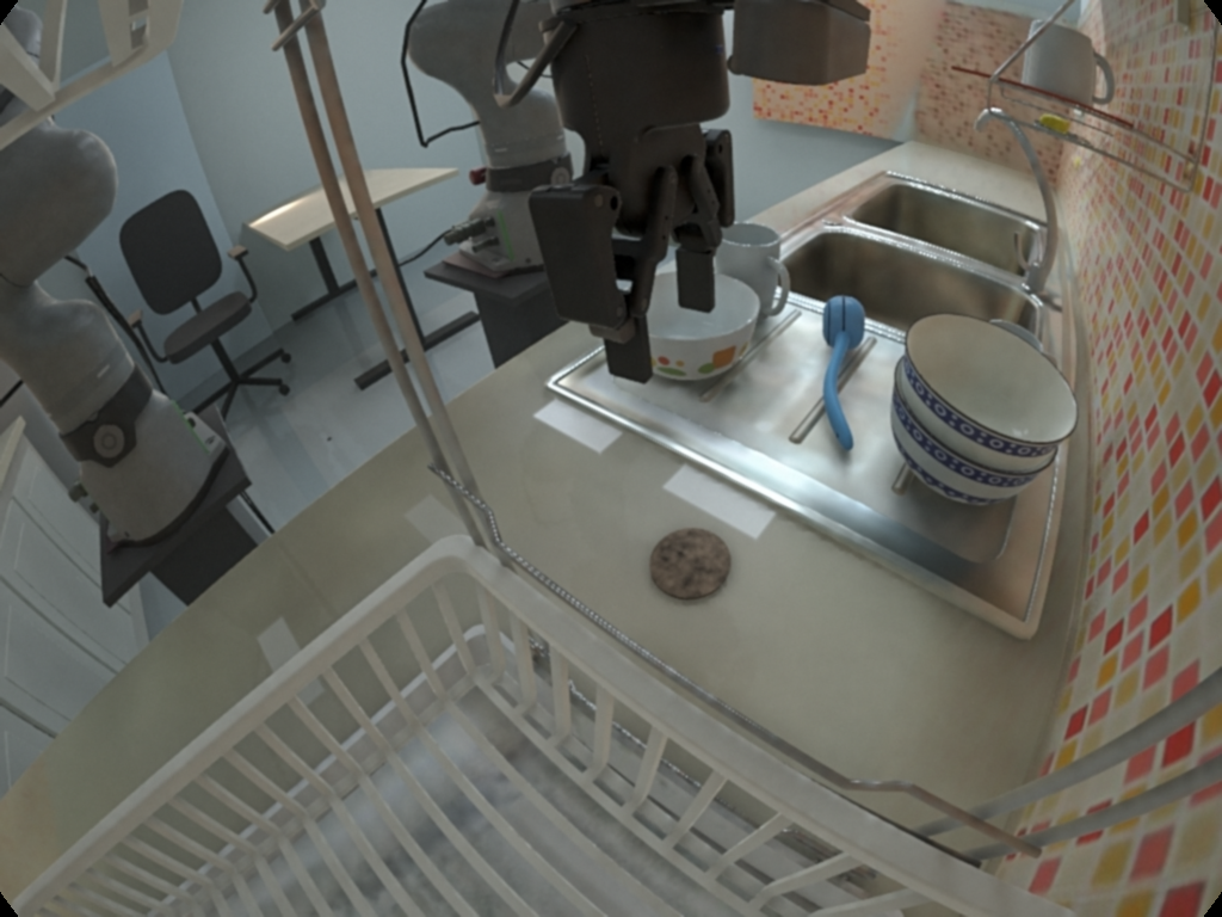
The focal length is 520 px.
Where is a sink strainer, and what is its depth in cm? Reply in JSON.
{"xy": [683, 559], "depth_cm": 35.5}
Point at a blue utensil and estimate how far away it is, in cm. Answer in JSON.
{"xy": [844, 314], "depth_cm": 47.6}
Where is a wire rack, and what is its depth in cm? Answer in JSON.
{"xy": [997, 116], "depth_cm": 27.7}
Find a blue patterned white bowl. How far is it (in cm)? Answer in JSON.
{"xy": [946, 465], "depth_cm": 31.3}
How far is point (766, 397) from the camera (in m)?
0.476
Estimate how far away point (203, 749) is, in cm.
15.5
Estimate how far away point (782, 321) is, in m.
0.565
